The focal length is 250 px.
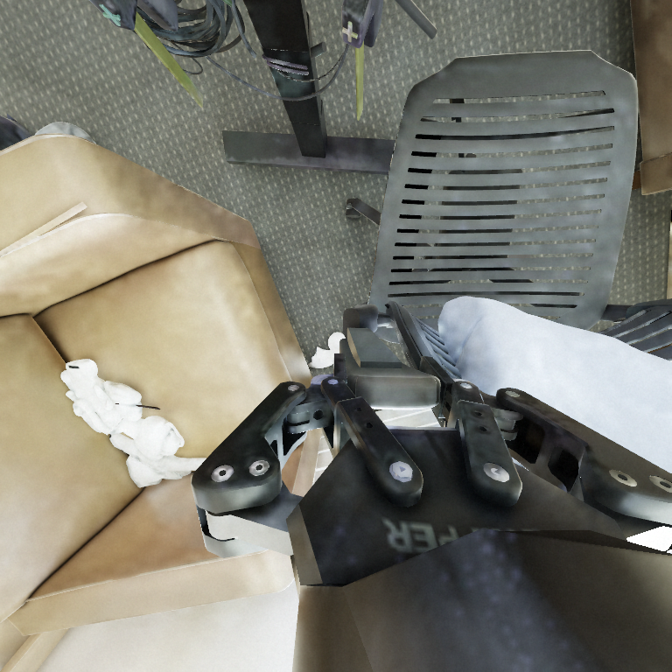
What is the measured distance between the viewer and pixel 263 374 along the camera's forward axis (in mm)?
618

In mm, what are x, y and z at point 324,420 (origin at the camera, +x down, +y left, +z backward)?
(40, 6, -117)

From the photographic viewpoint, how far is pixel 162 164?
88.1 centimetres

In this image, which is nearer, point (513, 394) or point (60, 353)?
point (513, 394)

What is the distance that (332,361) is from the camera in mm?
1043

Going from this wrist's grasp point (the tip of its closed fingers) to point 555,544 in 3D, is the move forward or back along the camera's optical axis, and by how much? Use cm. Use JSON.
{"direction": "back", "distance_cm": 13.4}

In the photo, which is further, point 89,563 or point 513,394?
point 89,563

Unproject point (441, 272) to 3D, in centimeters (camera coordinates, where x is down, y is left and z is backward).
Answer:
(-13.7, -22.8, -53.1)

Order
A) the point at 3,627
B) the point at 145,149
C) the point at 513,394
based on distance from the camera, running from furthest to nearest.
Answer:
the point at 145,149 → the point at 3,627 → the point at 513,394

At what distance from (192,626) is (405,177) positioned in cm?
111.1

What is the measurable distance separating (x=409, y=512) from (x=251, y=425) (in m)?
0.056

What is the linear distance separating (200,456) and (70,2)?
4.763 feet

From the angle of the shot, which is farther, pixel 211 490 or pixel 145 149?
pixel 145 149

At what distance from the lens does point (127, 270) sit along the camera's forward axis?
1.817ft

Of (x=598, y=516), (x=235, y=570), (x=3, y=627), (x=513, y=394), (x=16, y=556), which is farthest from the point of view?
(x=3, y=627)

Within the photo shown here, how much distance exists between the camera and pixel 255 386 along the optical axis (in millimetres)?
609

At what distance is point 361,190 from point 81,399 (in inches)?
40.40

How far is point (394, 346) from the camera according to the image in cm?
103.1

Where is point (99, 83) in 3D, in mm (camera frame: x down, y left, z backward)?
(-845, 792, -823)

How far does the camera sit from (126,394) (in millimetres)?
583

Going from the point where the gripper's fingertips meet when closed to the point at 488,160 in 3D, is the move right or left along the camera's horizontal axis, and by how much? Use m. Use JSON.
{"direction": "right", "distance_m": 0.253}

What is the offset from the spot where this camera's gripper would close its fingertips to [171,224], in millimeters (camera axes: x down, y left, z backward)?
(-210, 310, -252)

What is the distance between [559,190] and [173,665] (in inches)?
49.80

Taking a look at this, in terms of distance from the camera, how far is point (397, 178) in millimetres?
447

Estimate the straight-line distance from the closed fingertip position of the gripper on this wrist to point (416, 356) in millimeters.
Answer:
73

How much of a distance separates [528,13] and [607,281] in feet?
2.925

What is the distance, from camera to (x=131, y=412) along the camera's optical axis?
23.50 inches
